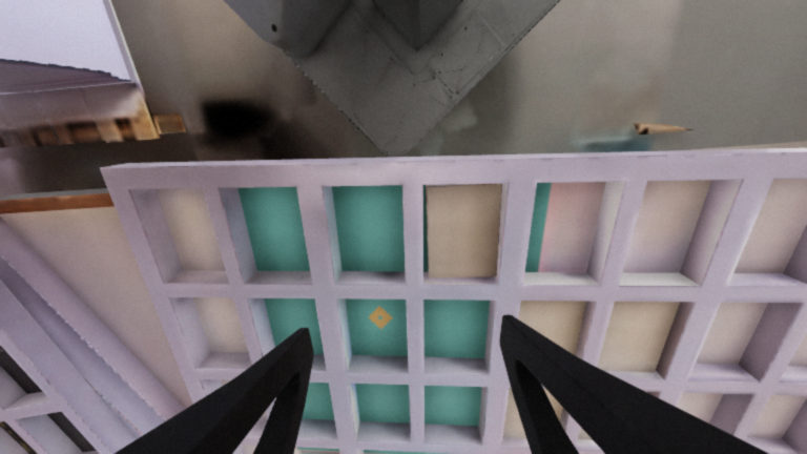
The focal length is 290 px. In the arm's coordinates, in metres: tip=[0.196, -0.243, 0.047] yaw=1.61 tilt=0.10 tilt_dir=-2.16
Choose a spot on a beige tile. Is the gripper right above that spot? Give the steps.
Beige tile: at (452, 207)
Spot straight below the gripper: (410, 267)
Error right in the image ≈ 0.022 m
Error up in the image ≈ 0.032 m
Image right, in the arm's axes = (cos(yaw), sin(yaw)) = (cos(1.61), sin(1.61)) = (-0.039, 0.999)
Image up, in the arm's axes = (-sin(yaw), cos(yaw)) = (-0.999, -0.039)
Move = error right × image right + error up × image up = 0.022 × (-0.039, 0.999) + 0.032 × (-0.999, -0.039) = (-0.033, 0.021) m
Target = tip + move = (0.196, -0.243) + (-0.033, 0.021) = (0.163, -0.222) m
Length of the move = √((-0.033)² + 0.021²) = 0.039 m
Lined up (within 0.02 m)? 0.039 ≥ 0.02, so no
